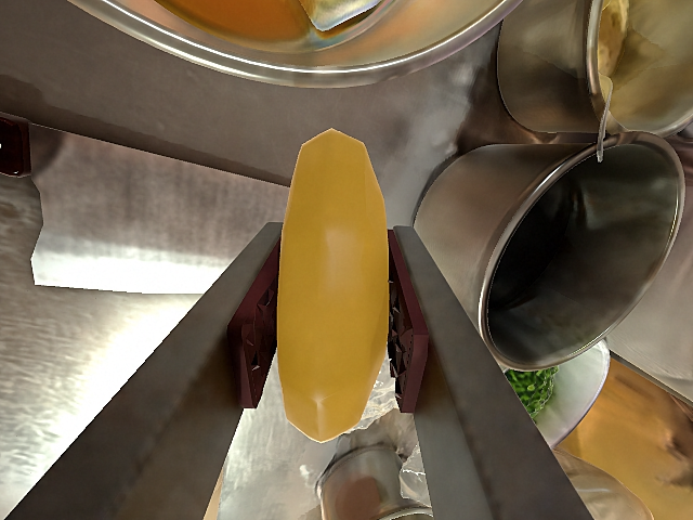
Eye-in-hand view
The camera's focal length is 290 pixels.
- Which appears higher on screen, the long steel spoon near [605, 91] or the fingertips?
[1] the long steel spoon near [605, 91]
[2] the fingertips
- [1]
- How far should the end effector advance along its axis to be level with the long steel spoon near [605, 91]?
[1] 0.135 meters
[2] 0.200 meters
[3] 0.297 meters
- [1]
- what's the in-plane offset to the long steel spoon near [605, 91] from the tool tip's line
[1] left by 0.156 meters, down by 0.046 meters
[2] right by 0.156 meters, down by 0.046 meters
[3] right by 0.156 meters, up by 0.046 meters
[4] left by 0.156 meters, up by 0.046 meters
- [3]
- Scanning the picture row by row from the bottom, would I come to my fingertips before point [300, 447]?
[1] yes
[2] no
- [2]
